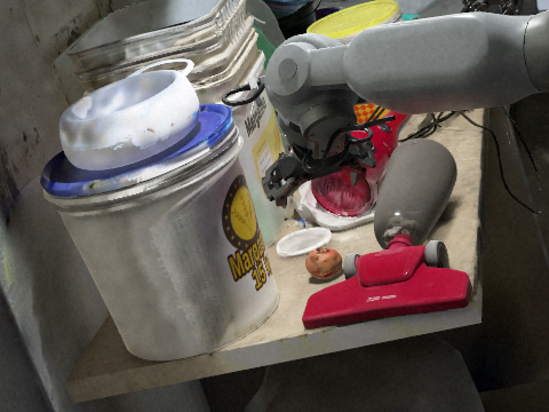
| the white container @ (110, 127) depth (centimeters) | 163 |
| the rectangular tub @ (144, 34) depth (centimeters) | 189 |
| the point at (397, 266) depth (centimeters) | 170 |
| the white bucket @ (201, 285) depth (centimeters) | 170 |
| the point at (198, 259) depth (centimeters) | 169 |
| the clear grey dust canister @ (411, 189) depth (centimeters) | 180 |
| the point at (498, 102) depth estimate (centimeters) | 120 |
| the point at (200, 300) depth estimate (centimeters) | 170 |
